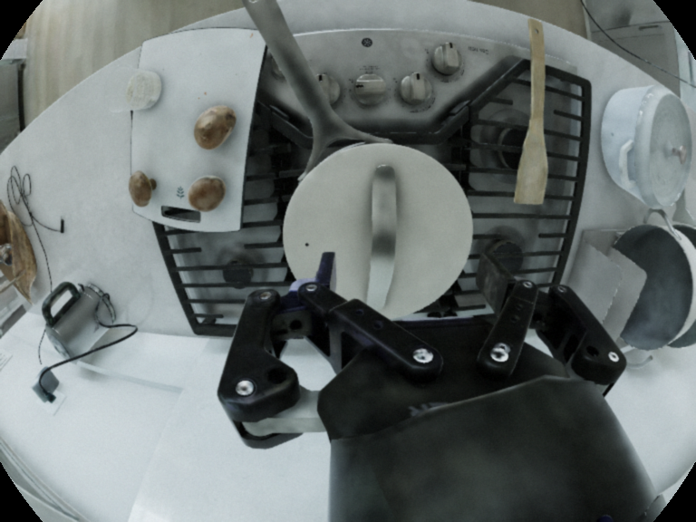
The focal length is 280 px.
Along the camera's viewing axis, the stove knob at pixel (375, 91) is 0.302 m out.
Comparing how far the spot at (155, 285) and the plastic cup at pixel (143, 88) are from the camera, the farther is the spot at (155, 285).
When the spot at (207, 230) and the brown mushroom at pixel (213, 193) are compared by distance to the camera, the closer is the brown mushroom at pixel (213, 193).
The range from the camera to the pot at pixel (286, 55) is 0.191 m.
The hob grate at pixel (575, 81) sits 0.265 m from the camera.
